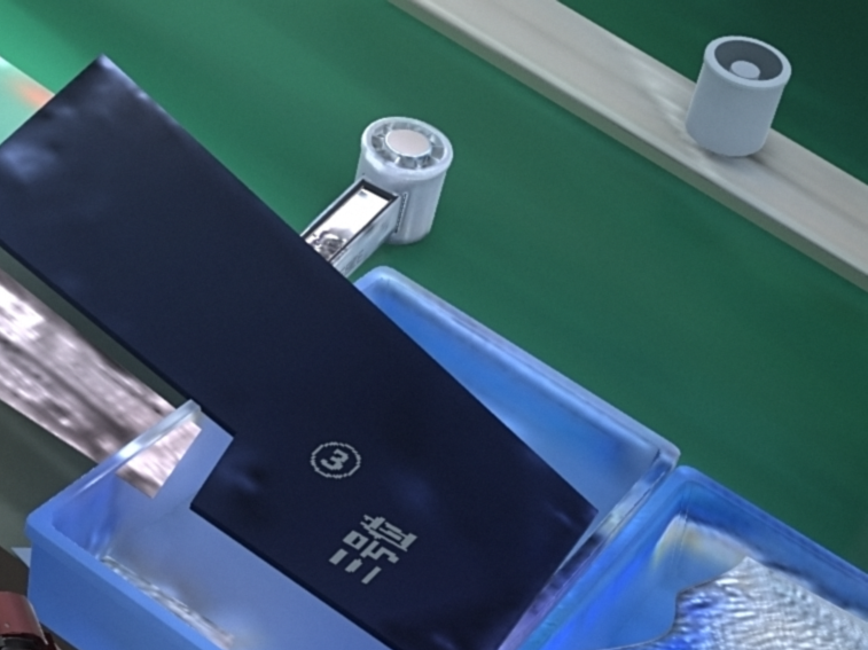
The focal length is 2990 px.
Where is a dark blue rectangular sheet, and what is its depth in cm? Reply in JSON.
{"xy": [392, 529], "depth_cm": 152.1}
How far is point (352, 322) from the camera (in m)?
1.64
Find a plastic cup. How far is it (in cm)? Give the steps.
Location: (740, 106)
Opposite edges: (717, 152), (755, 39)
Apparent size = √((755 - 717)² + (152 - 39)²) = 119 px
True size ≈ 7.6 cm
Depth = focal length × true size / apparent size = 2990 × 7.6 / 119 = 191.0 cm
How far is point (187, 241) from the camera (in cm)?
166.8
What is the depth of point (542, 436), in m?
1.65
